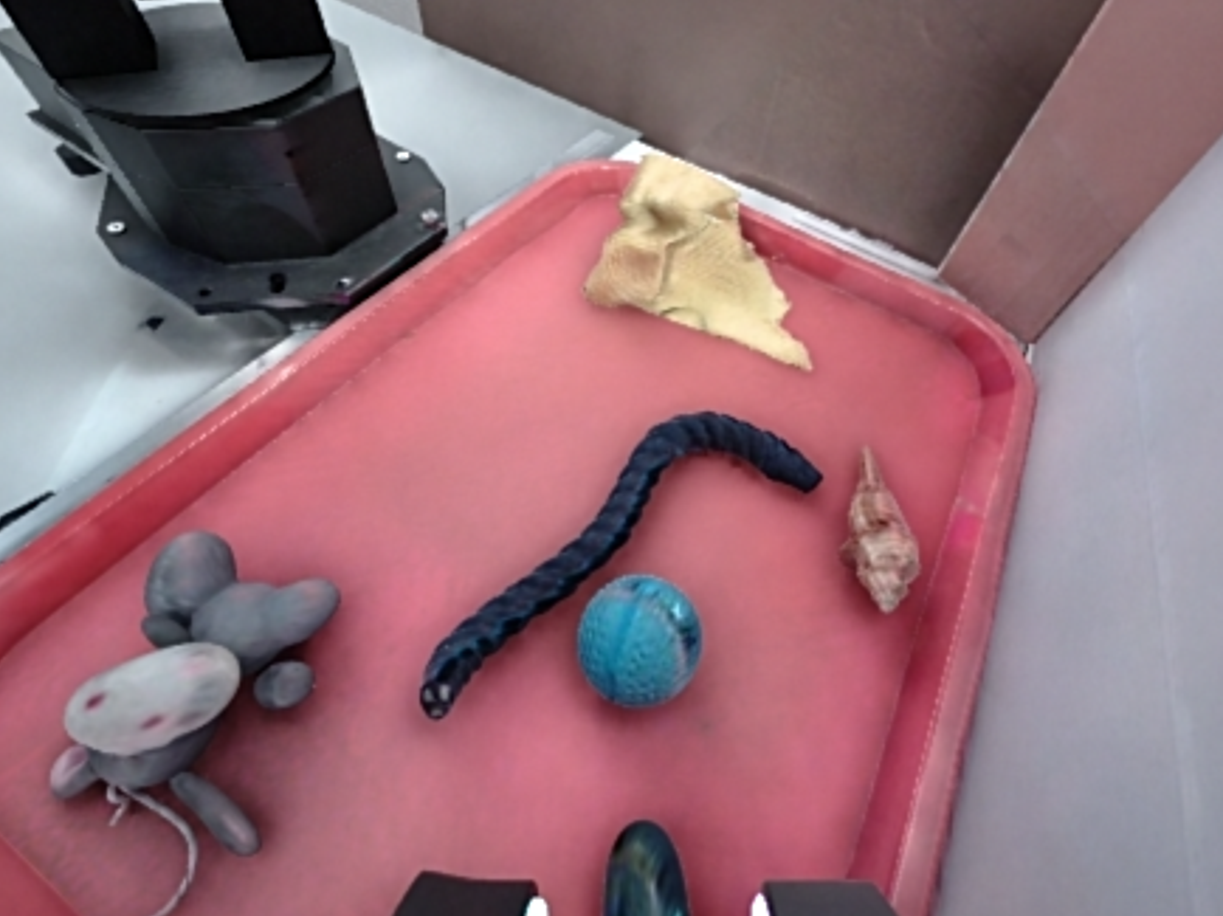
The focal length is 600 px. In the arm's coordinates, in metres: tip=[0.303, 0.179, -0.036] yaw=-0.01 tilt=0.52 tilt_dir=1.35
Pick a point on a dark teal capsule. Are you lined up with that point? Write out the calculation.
Dark teal capsule: pixel (649, 914)
Where the gripper would land: (640, 901)
Gap right in the image ≈ 0.002 m
Gap up in the image ≈ -0.003 m
Image right, in the arm's axes = (cos(yaw), sin(yaw)) = (cos(-0.01), sin(-0.01)) = (1.000, -0.010)
Image up, in the arm's axes = (-sin(yaw), cos(yaw)) = (0.010, 1.000)
Move = gap right · image right + gap up · image up = 0.002 · (1.000, -0.010) + (-0.003) · (0.010, 1.000) = (0.002, -0.003) m
New position = tip + move = (0.303, 0.179) + (0.002, -0.003) = (0.305, 0.176) m
Length of the move = √(0.002² + (-0.003)²) = 0.004 m
Lined up (within 0.02 m)? 0.004 < 0.02, so yes
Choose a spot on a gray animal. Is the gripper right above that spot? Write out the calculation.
Gray animal: pixel (198, 649)
Where the gripper would land: (640, 901)
Gap right in the image ≈ -0.128 m
Gap up in the image ≈ 0.056 m
Image right, in the arm's axes = (cos(yaw), sin(yaw)) = (cos(-0.01), sin(-0.01)) = (1.000, -0.010)
Image up, in the arm's axes = (-sin(yaw), cos(yaw)) = (0.010, 1.000)
Move = gap right · image right + gap up · image up = -0.128 · (1.000, -0.010) + 0.056 · (0.010, 1.000) = (-0.127, 0.057) m
New position = tip + move = (0.303, 0.179) + (-0.127, 0.057) = (0.176, 0.236) m
Length of the move = √((-0.127)² + 0.057²) = 0.139 m
Lined up (within 0.02 m)? 0.139 ≥ 0.02, so no
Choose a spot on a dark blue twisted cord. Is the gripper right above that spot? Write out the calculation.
Dark blue twisted cord: pixel (469, 646)
Where the gripper would land: (640, 901)
Gap right in the image ≈ -0.056 m
Gap up in the image ≈ 0.062 m
Image right, in the arm's axes = (cos(yaw), sin(yaw)) = (cos(-0.01), sin(-0.01)) = (1.000, -0.010)
Image up, in the arm's axes = (-sin(yaw), cos(yaw)) = (0.010, 1.000)
Move = gap right · image right + gap up · image up = -0.056 · (1.000, -0.010) + 0.062 · (0.010, 1.000) = (-0.055, 0.063) m
New position = tip + move = (0.303, 0.179) + (-0.055, 0.063) = (0.248, 0.242) m
Length of the move = √((-0.055)² + 0.063²) = 0.084 m
Lined up (within 0.02 m)? 0.084 ≥ 0.02, so no
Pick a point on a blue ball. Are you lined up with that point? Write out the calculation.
Blue ball: pixel (615, 629)
Where the gripper would land: (640, 901)
Gap right in the image ≈ -0.010 m
Gap up in the image ≈ 0.064 m
Image right, in the arm's axes = (cos(yaw), sin(yaw)) = (cos(-0.01), sin(-0.01)) = (1.000, -0.010)
Image up, in the arm's axes = (-sin(yaw), cos(yaw)) = (0.010, 1.000)
Move = gap right · image right + gap up · image up = -0.010 · (1.000, -0.010) + 0.064 · (0.010, 1.000) = (-0.009, 0.064) m
New position = tip + move = (0.303, 0.179) + (-0.009, 0.064) = (0.294, 0.243) m
Length of the move = √((-0.009)² + 0.064²) = 0.065 m
Lined up (within 0.02 m)? 0.065 ≥ 0.02, so no
